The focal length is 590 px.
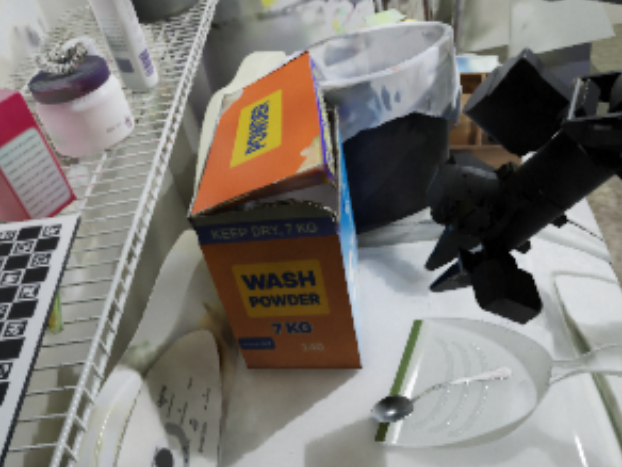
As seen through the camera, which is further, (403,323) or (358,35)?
(358,35)

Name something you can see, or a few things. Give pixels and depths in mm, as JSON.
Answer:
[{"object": "pink box", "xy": [3, 146], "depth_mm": 568}, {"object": "dustpan", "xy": [482, 410], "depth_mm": 694}, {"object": "white jar", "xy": [99, 129], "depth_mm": 712}]

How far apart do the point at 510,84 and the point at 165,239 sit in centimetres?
134.3

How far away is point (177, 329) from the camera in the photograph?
734 mm

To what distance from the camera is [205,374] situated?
0.73 metres

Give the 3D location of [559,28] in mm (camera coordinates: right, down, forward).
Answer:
(877, -716, 2199)

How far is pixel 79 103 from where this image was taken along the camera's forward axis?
2.272ft

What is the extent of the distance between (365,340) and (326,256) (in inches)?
8.42

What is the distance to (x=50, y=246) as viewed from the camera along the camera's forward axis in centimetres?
49.2

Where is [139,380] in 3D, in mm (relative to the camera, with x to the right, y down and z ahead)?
(-192, 165, 638)

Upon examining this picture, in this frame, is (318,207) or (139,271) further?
(139,271)

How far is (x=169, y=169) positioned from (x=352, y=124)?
1088 millimetres

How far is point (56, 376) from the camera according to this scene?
100.0 centimetres

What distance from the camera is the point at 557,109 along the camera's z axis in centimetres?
48.4

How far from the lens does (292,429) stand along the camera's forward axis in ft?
2.35

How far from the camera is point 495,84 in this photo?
1.601 feet

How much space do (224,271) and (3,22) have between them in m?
0.70

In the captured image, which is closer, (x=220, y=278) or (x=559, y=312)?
(x=220, y=278)
